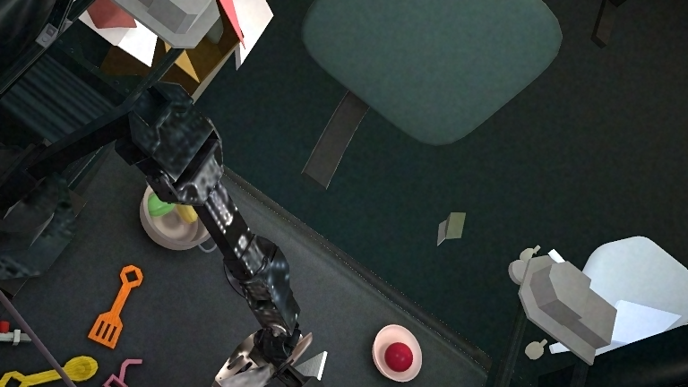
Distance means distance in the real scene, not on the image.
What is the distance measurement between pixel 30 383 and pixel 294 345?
37.0 centimetres

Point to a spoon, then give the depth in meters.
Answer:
(85, 365), 1.161 meters

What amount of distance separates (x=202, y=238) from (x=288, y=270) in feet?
0.908

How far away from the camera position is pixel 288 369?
3.675ft

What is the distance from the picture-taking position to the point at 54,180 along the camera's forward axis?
3.730 feet

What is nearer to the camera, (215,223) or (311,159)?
(215,223)

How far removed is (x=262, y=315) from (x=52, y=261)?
13.52 inches

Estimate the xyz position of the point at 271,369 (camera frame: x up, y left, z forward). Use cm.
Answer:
(-24.5, 10.0, 112.5)

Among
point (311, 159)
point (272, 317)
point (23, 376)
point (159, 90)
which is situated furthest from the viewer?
point (311, 159)

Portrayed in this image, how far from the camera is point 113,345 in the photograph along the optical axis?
3.913ft

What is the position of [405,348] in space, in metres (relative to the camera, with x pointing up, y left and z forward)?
(-0.271, -0.107, 1.407)

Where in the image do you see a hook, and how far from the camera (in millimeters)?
(120, 381), 1171 millimeters

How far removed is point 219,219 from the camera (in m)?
0.937

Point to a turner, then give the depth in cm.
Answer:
[107,328], 119.8 cm

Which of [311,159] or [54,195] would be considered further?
[311,159]

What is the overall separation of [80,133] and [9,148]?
324mm

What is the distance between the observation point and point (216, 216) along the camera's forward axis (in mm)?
931

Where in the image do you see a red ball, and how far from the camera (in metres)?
(396, 355), 1.398 metres

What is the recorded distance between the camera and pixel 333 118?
2.029 meters

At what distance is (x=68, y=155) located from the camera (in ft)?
3.105

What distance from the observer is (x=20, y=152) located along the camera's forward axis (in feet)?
3.697
